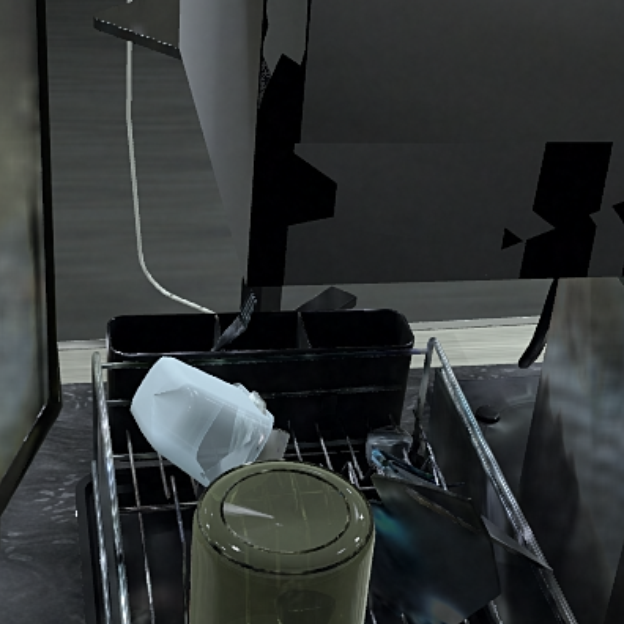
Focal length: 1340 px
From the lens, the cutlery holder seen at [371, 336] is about 1.191 metres away.
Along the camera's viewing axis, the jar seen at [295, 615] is 0.795 metres out.
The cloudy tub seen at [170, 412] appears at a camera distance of 0.973 metres.
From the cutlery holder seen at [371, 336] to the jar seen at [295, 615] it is 0.431 metres.
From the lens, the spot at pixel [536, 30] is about 0.706 metres away.
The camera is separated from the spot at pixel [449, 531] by 0.877 metres.
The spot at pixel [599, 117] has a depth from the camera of 0.609 metres.
